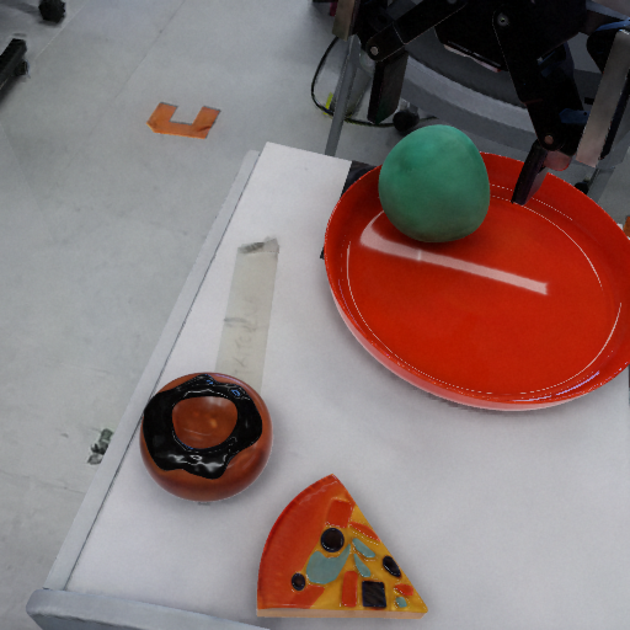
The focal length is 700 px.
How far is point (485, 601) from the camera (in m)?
0.299
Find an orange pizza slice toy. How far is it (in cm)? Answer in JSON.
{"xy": [316, 548], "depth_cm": 29.0}
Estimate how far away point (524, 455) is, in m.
0.342
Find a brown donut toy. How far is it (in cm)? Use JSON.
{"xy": [222, 436], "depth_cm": 30.9}
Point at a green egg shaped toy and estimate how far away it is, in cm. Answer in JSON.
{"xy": [431, 186], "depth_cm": 37.5}
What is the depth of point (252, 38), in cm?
196.9
